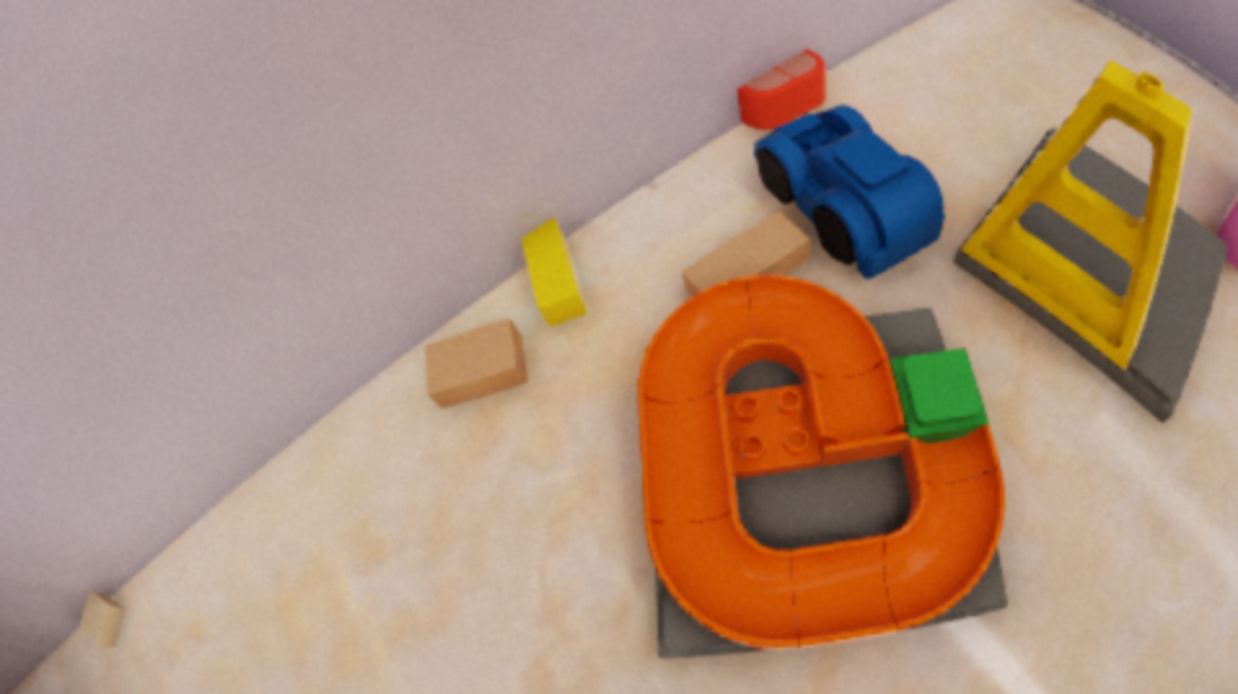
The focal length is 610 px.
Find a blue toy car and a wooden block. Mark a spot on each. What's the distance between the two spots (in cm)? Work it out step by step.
Blue toy car: at (897, 208), depth ≈ 23.3 cm
Wooden block: at (477, 369), depth ≈ 26.9 cm
Gap in the image plane ≈ 19.5 cm
Depth gap = 26.9 − 23.3 = 3.6 cm
Total distance = √(gap in the image plane² + depth gap²) = √(19.5² + 3.6²) = 19.8 cm
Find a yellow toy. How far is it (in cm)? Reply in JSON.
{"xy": [1140, 99], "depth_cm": 11.9}
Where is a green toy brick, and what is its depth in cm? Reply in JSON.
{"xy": [956, 405], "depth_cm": 18.6}
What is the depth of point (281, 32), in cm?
17.0
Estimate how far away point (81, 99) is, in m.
0.139
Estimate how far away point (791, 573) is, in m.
0.190
